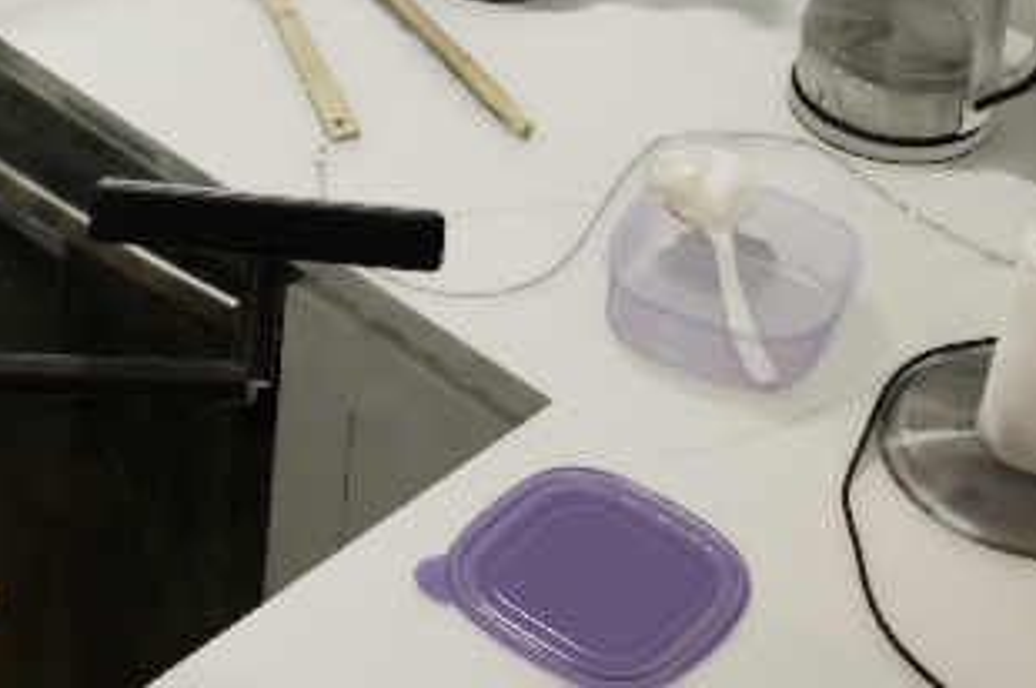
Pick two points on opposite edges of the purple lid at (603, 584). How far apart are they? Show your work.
True span ≈ 17.0 cm
Edges: (488, 507), (708, 654)
Apparent span = √((708 − 488)² + (654 − 507)²) = 265 px
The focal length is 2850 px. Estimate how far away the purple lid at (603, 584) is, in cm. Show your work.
Distance = focal length × true span / apparent span = 2850 × 17.0 / 265 = 182.8 cm
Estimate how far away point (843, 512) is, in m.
1.832
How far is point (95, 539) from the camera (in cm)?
244.5
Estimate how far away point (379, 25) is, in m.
2.282
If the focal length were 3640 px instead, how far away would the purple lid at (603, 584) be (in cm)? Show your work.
Distance = focal length × true span / apparent span = 3640 × 17.0 / 265 = 233.5 cm
